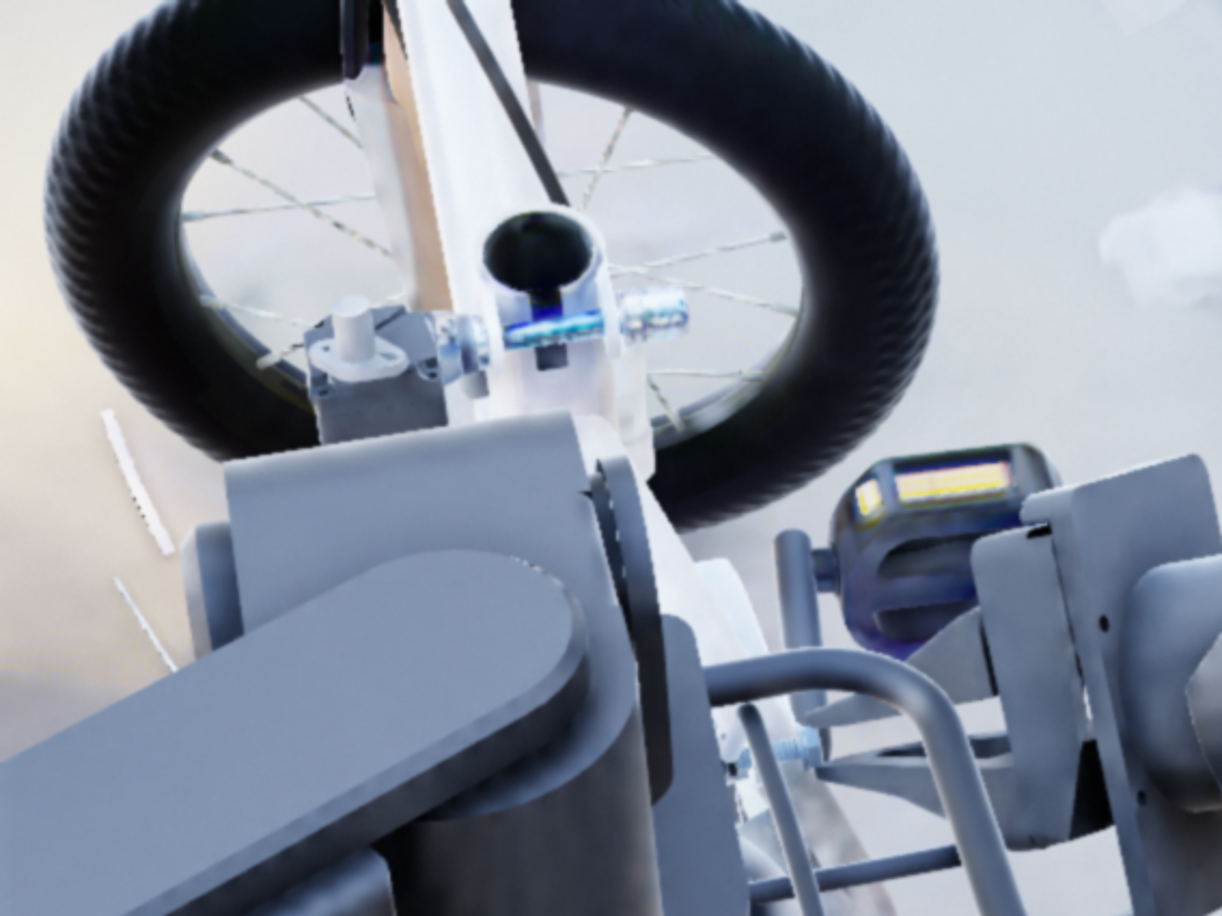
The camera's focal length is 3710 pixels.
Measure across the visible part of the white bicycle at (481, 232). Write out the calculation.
True size: about 32.8 cm
Edges: (88, 68), (896, 405)
Size in the image = sqrt((896 - 88)^2 + (405 - 68)^2) = 875 px
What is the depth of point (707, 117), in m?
1.286
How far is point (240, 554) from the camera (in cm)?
58.0
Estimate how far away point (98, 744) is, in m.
0.530
